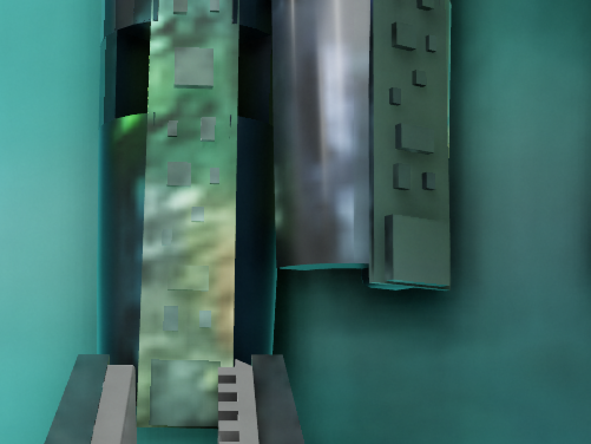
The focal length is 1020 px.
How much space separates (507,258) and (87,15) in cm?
7.6

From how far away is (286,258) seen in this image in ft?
0.416

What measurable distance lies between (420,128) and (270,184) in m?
0.021

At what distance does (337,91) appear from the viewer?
12.6cm

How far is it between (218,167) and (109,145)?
0.62 inches

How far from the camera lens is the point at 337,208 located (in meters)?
0.124

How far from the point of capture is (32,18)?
163 mm

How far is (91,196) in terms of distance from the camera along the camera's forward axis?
0.505ft

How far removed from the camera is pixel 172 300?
4.94 inches

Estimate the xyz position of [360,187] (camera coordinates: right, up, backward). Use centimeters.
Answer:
(0.8, 0.4, -12.4)

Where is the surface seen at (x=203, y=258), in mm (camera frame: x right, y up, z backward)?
(-11, -4, -127)

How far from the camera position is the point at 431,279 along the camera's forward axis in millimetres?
123

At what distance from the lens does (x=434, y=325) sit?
140mm

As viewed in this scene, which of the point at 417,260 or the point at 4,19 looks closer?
the point at 417,260

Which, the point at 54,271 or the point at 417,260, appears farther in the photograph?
the point at 54,271

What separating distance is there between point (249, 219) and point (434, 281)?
25 mm

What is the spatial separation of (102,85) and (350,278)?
0.143 ft

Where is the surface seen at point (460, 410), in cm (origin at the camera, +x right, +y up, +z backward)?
(2.1, -2.4, -13.6)

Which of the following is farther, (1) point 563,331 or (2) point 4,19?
(2) point 4,19

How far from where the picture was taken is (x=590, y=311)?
0.136 metres
